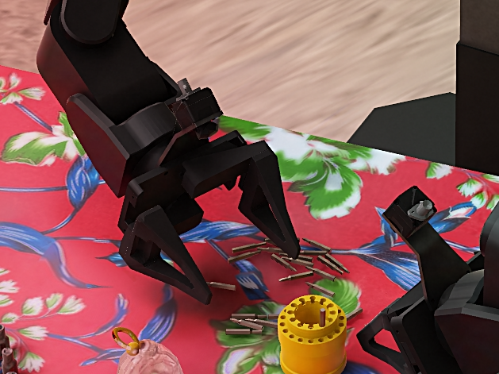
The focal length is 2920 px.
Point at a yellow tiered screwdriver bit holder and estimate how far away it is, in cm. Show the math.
Pixel: (305, 348)
Edge pixels: (279, 339), (345, 339)
Apparent span = 345 - 279 = 66 px
Actual span ~ 4.9 cm
Distance = focal length * actual span / apparent span = 2920 * 4.9 / 66 = 216.8 cm
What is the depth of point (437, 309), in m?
2.054
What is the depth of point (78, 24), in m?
2.224
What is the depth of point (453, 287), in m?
2.065
